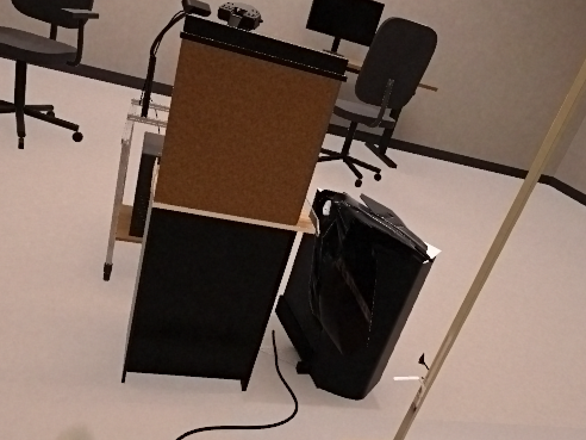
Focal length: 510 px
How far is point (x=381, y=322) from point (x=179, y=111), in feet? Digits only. 2.6
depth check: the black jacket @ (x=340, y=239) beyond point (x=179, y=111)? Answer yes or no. Yes
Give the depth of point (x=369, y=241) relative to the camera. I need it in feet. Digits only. 4.4
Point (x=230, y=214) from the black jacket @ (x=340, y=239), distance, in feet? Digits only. 1.3
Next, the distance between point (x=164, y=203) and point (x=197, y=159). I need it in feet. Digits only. 0.4
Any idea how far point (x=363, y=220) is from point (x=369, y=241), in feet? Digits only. 0.2
